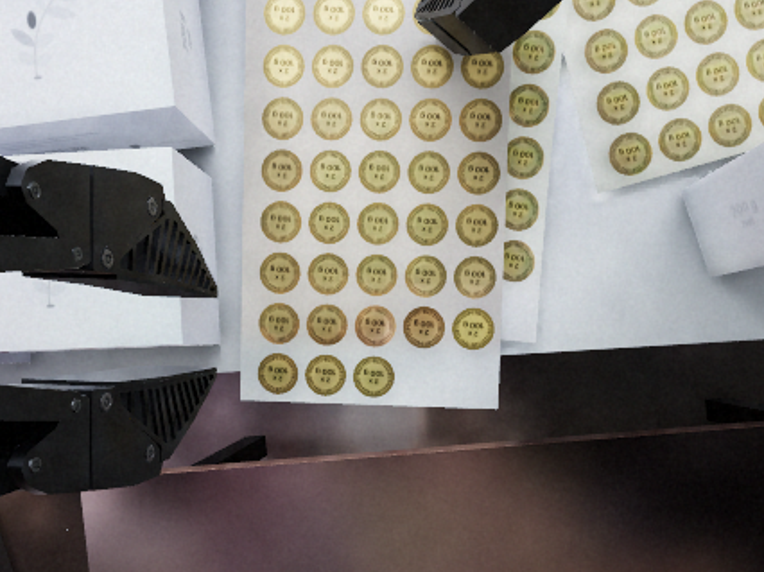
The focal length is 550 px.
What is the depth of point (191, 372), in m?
0.181
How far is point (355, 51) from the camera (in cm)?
27.9
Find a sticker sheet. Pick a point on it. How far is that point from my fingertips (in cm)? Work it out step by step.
Where the fingertips would meet: pixel (179, 331), depth: about 20.2 cm
Sticker sheet: pixel (544, 60), depth: about 27.6 cm
Forward = object depth - fingertip depth = 27.6 - 20.2 = 7.4 cm
Right of the fingertips: about 15.3 cm
Down from the fingertips: about -14.1 cm
Distance = sqrt(forward^2 + right^2 + down^2) = sqrt(7.4^2 + 15.3^2 + (-14.1)^2) = 22.1 cm
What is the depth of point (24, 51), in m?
0.243
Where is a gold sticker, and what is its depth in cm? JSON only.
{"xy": [280, 372], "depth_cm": 28.8}
